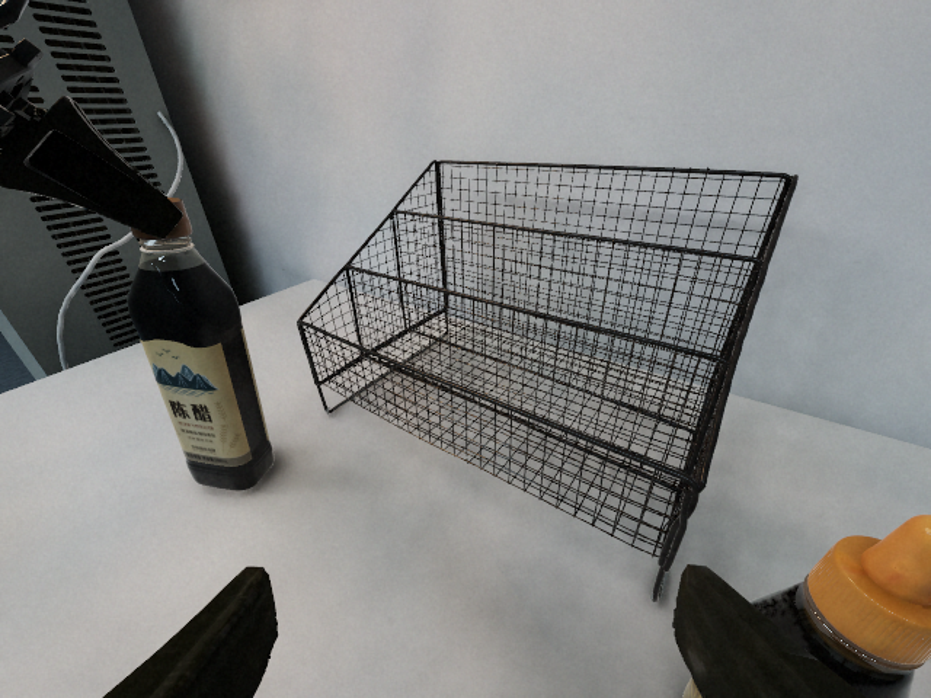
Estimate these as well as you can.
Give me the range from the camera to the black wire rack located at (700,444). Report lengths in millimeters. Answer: 257
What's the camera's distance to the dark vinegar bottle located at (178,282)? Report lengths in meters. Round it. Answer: 0.26
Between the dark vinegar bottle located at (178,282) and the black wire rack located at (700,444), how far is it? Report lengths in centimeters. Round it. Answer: 37
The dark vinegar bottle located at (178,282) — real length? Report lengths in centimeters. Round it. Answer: 21
